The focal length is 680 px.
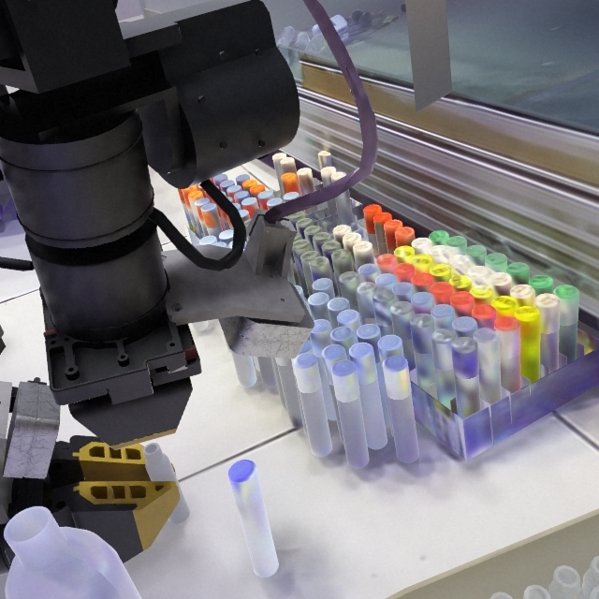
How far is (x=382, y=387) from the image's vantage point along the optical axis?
1.568ft

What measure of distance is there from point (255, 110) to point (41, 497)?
0.260m

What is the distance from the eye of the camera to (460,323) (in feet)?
1.468

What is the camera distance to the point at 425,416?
0.483 metres

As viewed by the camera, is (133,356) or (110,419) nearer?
(133,356)

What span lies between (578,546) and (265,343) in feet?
0.589

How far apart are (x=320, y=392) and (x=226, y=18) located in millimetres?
257

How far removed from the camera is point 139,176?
10.90 inches

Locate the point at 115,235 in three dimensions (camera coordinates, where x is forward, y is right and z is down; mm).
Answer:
(278, -76, -26)

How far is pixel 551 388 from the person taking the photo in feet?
1.548

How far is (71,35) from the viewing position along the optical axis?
0.744 feet

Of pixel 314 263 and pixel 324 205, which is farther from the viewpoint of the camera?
pixel 324 205

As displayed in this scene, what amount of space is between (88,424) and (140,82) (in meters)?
0.167

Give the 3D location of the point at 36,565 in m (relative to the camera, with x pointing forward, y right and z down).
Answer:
(0.297, -0.115, 0.117)

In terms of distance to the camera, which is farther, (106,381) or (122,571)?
(122,571)

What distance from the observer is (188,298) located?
32.8cm

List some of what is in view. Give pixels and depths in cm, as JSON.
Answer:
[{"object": "frosted vial", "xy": [159, 463], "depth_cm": 43.1}, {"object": "capped vial", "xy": [460, 359], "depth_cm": 42.3}]

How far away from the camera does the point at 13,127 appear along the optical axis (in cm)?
25.4
